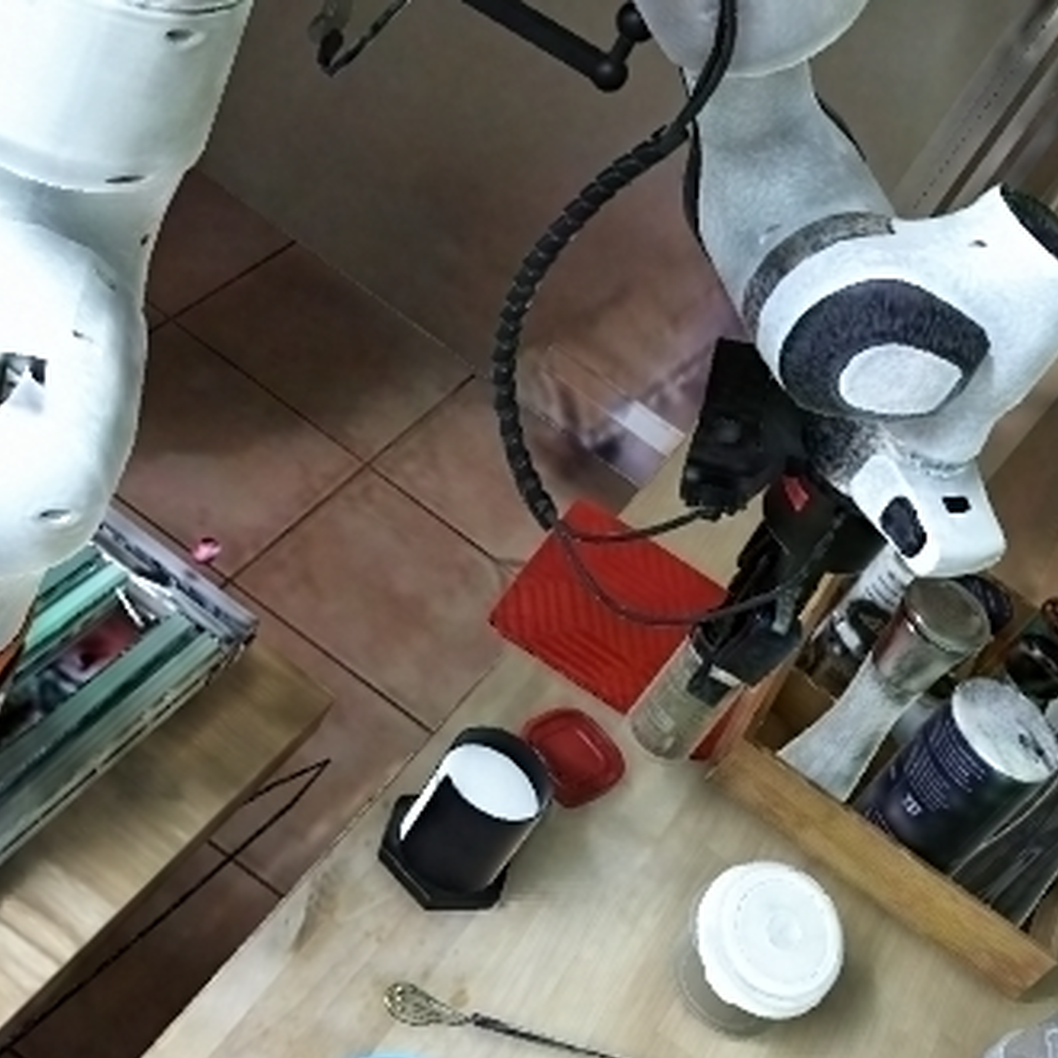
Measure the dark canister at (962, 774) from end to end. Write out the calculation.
Real size ≈ 13.1 cm
Edges: (900, 842), (1031, 702)
Apparent size = √((1031 − 900)² + (842 − 702)²) = 192 px
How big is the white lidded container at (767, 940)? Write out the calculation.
Real size ≈ 9.1 cm
Edges: (771, 863), (771, 1016)
Apparent size = 1016 − 863 = 153 px
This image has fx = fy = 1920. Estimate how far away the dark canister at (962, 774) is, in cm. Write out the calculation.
Depth = focal length × real size ÷ apparent size = 1920 × 13.1 ÷ 192 = 131.0 cm
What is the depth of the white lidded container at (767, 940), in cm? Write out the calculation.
Depth = focal length × real size ÷ apparent size = 1920 × 9.1 ÷ 153 = 114.2 cm
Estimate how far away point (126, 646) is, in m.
1.217
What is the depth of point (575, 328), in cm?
296.7
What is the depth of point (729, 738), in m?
1.360
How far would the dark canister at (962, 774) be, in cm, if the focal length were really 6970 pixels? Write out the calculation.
Depth = focal length × real size ÷ apparent size = 6970 × 13.1 ÷ 192 = 475.6 cm
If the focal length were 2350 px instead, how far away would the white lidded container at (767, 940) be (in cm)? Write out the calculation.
Depth = focal length × real size ÷ apparent size = 2350 × 9.1 ÷ 153 = 139.8 cm
